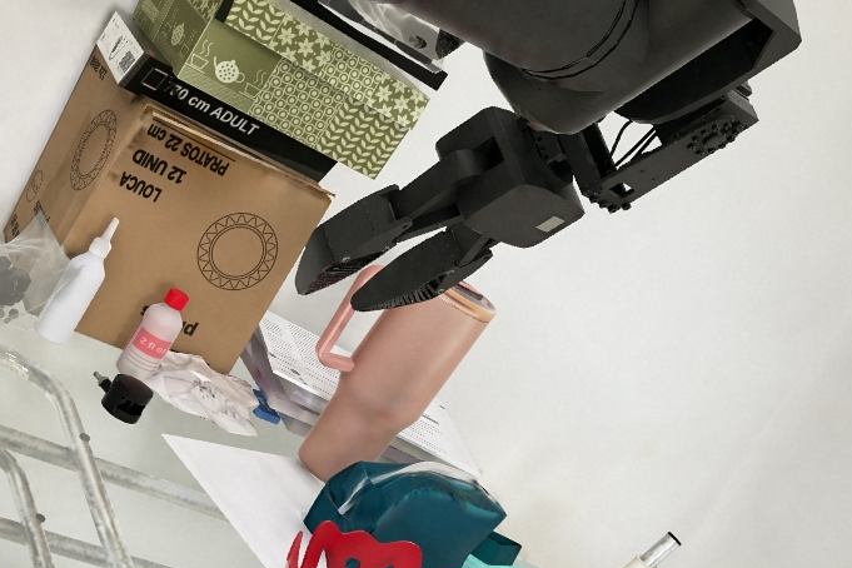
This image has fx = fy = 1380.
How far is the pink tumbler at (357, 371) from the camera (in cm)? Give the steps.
Real span ~ 13.8 cm
Edges: (315, 346), (423, 412)
Apparent span = sqrt((423 - 315)**2 + (412 - 346)**2) = 127 px
Distance from the camera = focal length * real span / apparent span = 1380 * 13.8 / 127 = 150.0 cm
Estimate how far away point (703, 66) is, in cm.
70.3
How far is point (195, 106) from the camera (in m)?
1.45
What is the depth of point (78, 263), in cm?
140.1
